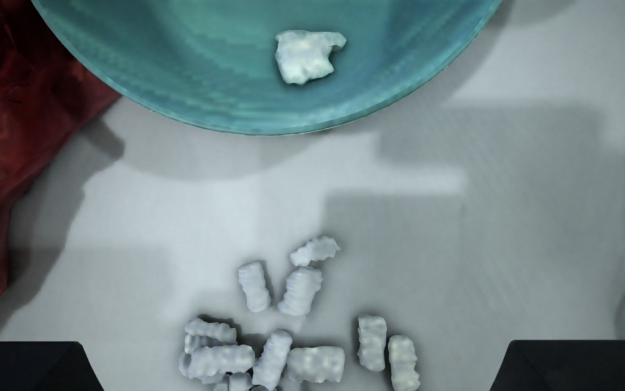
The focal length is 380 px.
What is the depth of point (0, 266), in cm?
18.2
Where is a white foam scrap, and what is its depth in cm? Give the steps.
Pixel: (301, 63)
Edge pixels: (310, 31), (310, 80)
Apparent size = 80 - 31 = 49 px
True size ≈ 2.3 cm
Distance = focal length · true size / apparent size = 380 · 2.3 / 49 = 17.8 cm
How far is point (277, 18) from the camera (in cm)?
18.3
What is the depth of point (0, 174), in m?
0.141
